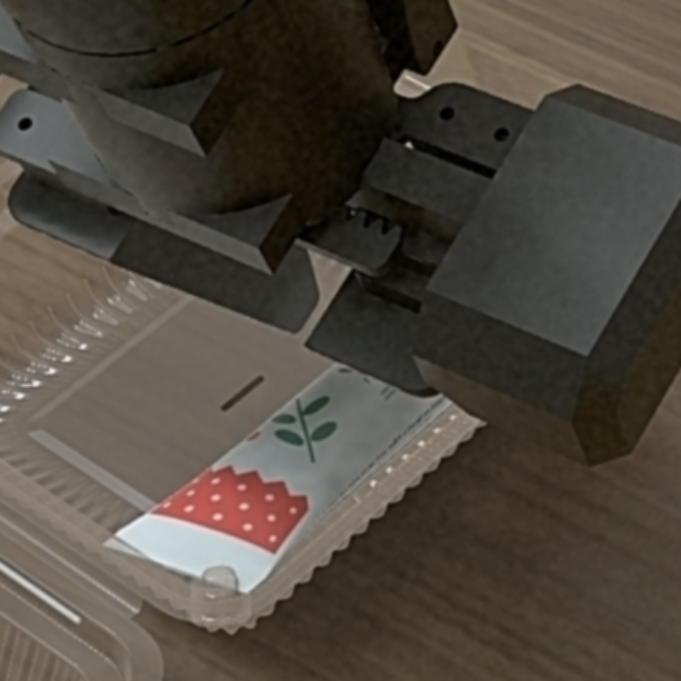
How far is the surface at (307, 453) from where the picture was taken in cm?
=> Its depth is about 58.0 centimetres.
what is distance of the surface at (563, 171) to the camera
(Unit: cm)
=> Around 49.0 centimetres.
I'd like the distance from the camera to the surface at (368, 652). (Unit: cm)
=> 58.2 centimetres from the camera.
